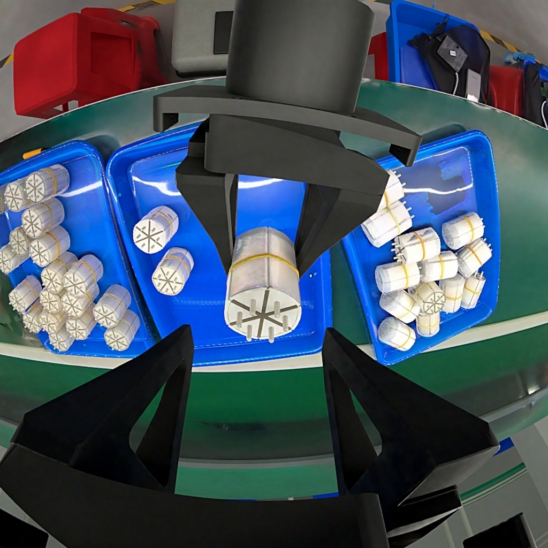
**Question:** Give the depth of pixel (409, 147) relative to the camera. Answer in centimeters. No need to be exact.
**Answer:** 9 cm

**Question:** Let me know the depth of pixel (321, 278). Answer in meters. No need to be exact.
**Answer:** 0.36 m

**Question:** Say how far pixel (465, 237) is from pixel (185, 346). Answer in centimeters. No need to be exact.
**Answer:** 38 cm

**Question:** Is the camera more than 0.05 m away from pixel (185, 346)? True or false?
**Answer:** true

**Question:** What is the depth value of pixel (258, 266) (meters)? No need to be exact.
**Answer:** 0.14 m

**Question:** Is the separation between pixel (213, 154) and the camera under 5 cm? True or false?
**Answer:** false

